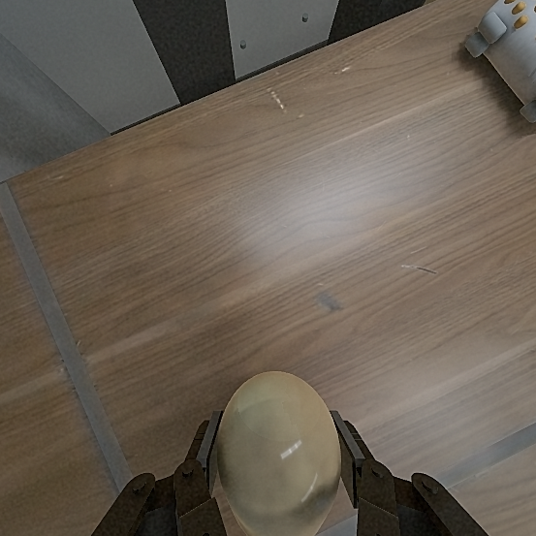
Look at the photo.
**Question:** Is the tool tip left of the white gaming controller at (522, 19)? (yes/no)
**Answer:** yes

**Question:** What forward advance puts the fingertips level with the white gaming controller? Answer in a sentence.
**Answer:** Projected onto the approach axis, the distance from the fingertips to the white gaming controller comes to 2.2 cm.

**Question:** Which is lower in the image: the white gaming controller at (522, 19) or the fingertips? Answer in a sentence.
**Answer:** The fingertips are lower in the image.

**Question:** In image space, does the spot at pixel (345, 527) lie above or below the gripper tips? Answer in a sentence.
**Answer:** In the image, the spot at pixel (345, 527) is below the gripper tips.

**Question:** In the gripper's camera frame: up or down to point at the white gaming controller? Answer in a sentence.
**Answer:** Per the wrist feed, pointing the jaws at the white gaming controller needs a move up.

